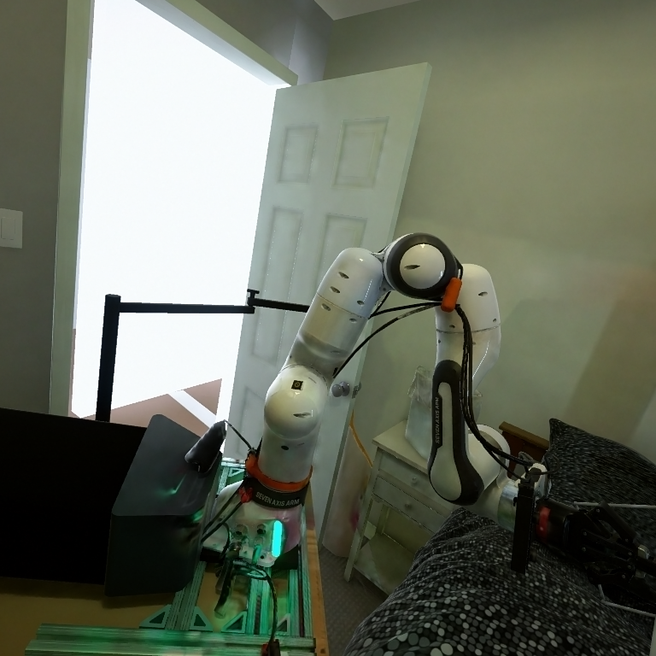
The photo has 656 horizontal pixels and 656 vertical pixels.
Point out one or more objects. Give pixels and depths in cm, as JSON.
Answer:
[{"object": "small black gadget", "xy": [207, 452], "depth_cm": 72.3}]

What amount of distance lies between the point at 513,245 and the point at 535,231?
0.082m

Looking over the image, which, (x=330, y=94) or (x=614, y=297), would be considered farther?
(x=330, y=94)

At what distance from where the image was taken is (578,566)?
0.894 m

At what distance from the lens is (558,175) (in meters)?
1.278

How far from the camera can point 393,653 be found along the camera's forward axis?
681 mm

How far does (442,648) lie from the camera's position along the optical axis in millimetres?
663

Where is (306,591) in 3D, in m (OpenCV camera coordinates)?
(-0.041, 0.498, 0.686)

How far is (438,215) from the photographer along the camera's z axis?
5.068 feet

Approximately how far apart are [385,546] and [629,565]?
4.349ft

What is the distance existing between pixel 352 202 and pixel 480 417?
1.012 meters

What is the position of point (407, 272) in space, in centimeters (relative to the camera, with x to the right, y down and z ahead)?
(12.1, -8.5, 55.8)

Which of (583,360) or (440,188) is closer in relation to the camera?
(583,360)

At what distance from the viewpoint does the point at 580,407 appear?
1273 mm

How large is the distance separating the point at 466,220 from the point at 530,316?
45.2cm

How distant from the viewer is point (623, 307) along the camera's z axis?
3.897 feet

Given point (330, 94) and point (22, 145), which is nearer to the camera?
point (22, 145)

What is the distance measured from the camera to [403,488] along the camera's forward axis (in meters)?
1.390
